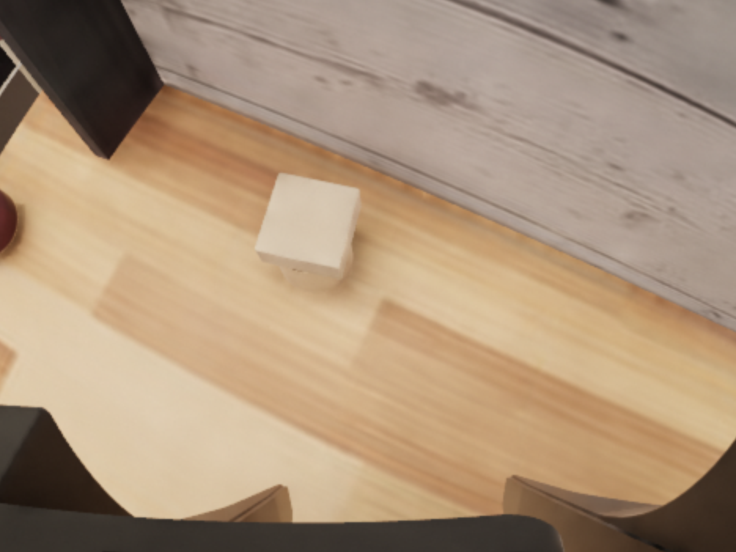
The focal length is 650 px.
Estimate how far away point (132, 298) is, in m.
0.245
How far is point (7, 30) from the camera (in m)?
0.169
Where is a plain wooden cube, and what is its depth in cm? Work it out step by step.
Pixel: (316, 235)
Edges: (297, 270), (319, 181)
Size in the image = √((319 − 297)² + (270 − 181)²) = 92 px
True size ≈ 3.0 cm
Distance = focal length × true size ÷ size in the image = 650 × 3.0 ÷ 92 = 21.2 cm
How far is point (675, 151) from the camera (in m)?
0.158
